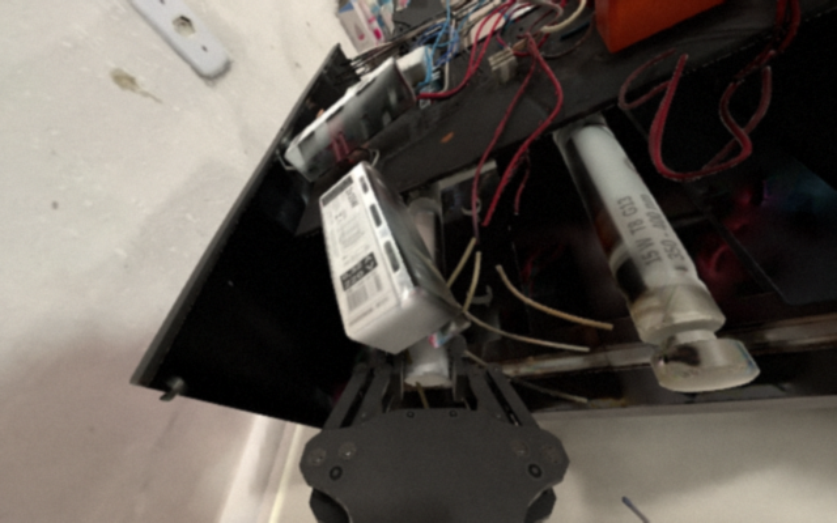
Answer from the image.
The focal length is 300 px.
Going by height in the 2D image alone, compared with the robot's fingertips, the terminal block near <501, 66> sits higher.
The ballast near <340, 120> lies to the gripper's left.
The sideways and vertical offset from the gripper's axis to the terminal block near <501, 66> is 55 mm to the right and 149 mm up.
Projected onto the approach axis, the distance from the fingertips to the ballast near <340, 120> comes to 109 mm.
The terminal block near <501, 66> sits 192 mm from the gripper's fingertips.
